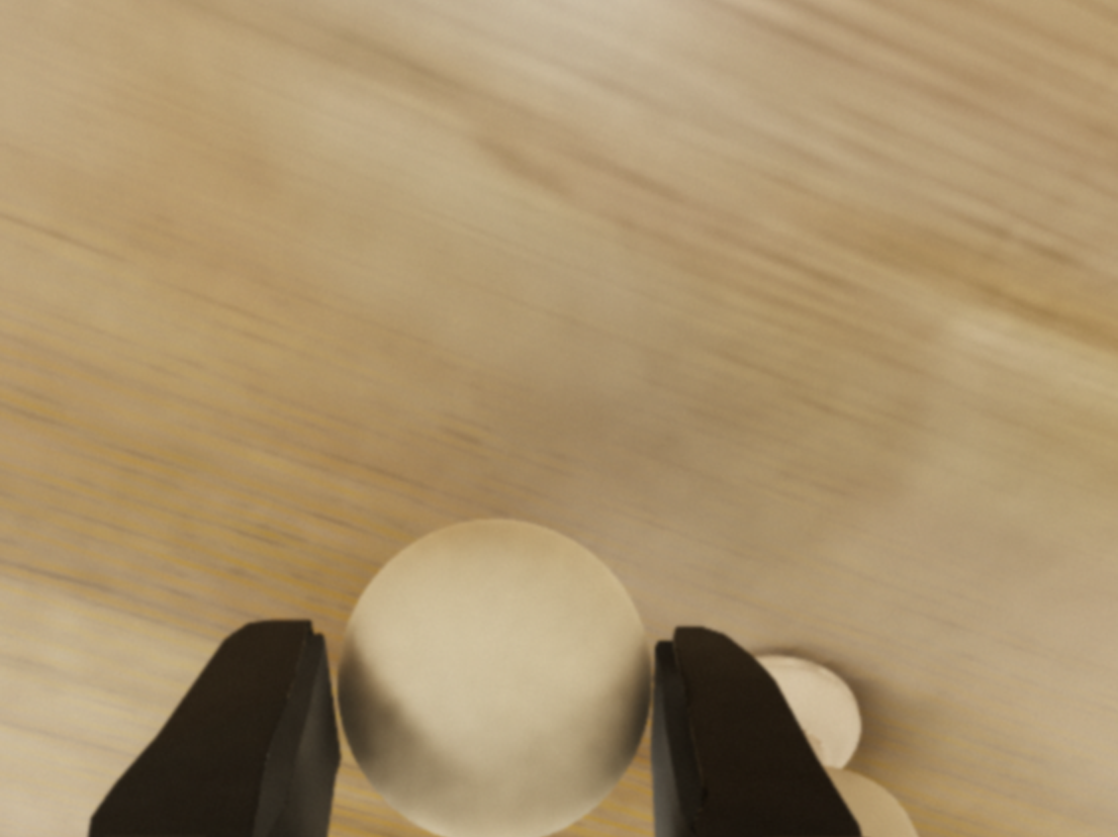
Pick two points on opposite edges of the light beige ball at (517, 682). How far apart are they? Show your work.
Real size ≈ 3.9 cm
Edge pixels: (337, 682), (652, 682)
Size in the image = 652 − 337 = 315 px
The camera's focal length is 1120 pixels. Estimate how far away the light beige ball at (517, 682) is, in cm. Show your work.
Depth = focal length × real size / size in the image = 1120 × 3.9 / 315 = 13.9 cm
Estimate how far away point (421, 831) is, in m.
0.266
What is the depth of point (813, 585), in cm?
22.8
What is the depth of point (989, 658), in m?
0.238
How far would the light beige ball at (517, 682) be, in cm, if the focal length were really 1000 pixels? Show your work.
Depth = focal length × real size / size in the image = 1000 × 3.9 / 315 = 12.4 cm
